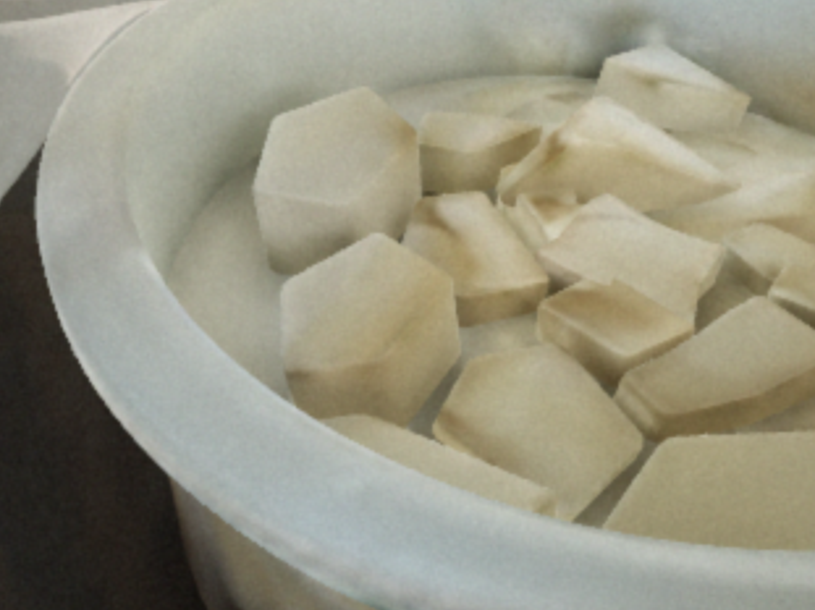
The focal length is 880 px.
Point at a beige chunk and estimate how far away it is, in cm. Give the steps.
Location: (740, 352)
Edge pixels: (702, 331), (756, 421)
Size in the image = sqrt((756 - 702)**2 + (421 - 331)**2) = 105 px
Actual size ~ 2.0 cm
Distance from the camera = focal length * actual size / size in the image = 880 * 2.0 / 105 = 16.8 cm
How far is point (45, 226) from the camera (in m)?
0.128
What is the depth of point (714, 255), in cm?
19.8
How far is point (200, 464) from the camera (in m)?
0.098
